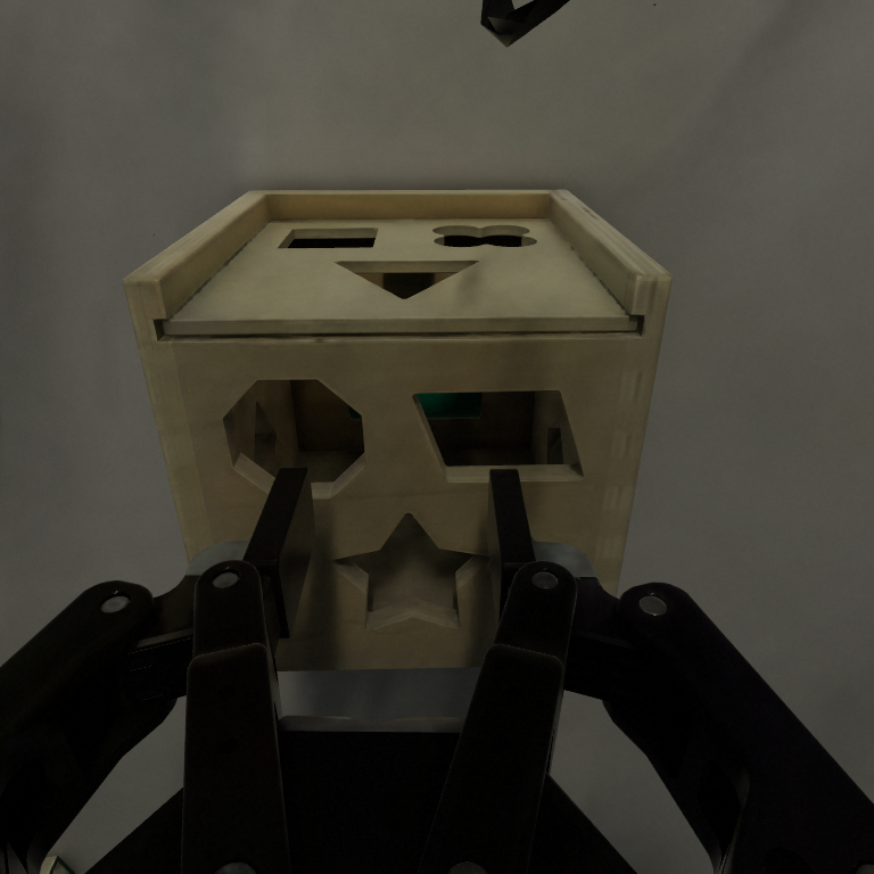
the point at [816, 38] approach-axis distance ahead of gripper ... 7 inches
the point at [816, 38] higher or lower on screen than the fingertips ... higher
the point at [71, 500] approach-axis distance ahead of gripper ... 6 inches
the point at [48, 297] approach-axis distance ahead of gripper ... 6 inches
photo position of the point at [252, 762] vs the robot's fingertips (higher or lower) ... lower
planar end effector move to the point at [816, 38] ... 6 inches to the right / 4 inches up
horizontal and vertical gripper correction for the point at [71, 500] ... 8 inches to the left / 5 inches down
